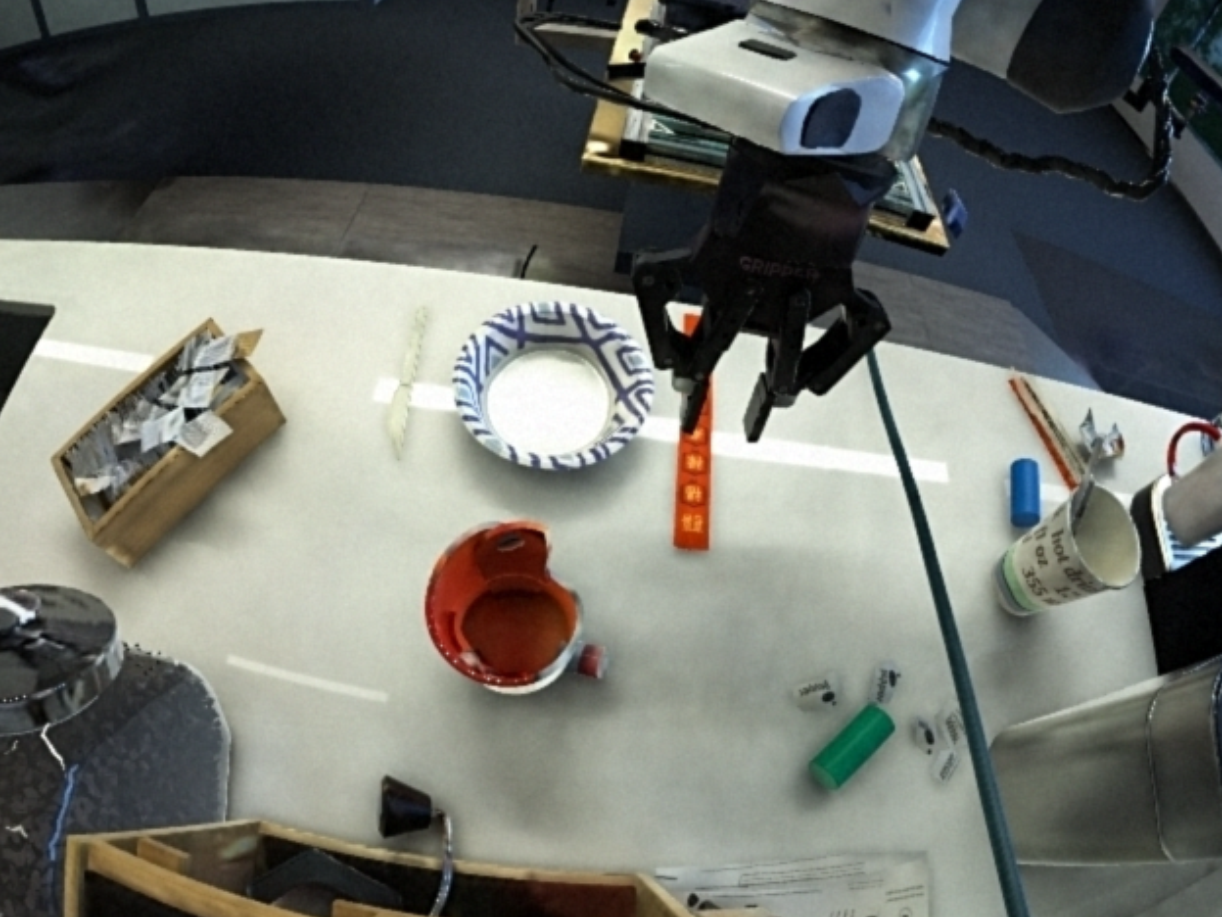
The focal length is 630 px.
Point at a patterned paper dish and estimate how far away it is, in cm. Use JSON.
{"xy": [574, 412], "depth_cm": 49.1}
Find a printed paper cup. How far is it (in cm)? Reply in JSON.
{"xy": [1021, 577], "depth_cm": 43.7}
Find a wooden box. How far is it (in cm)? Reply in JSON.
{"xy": [106, 526], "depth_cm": 30.6}
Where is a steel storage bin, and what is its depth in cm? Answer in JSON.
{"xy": [1066, 796], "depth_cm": 30.1}
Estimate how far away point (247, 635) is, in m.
0.349
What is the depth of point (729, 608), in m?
0.430
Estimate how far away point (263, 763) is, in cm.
30.7
